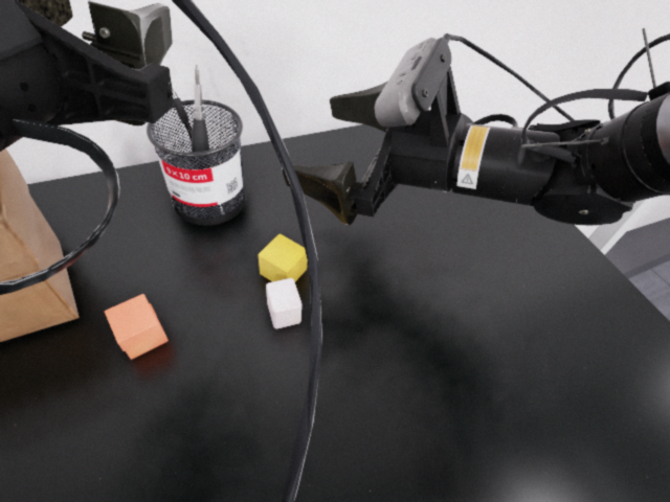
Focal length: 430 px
nearest to cam (the black screwdriver at (201, 130)|the orange block at (136, 324))	The orange block
pixel (5, 313) distance from lens	33.8 centimetres
camera range to the white block at (284, 301)	37.8 centimetres
farther target (pixel (466, 50), the black mesh pen holder at (228, 194))	Pixel (466, 50)
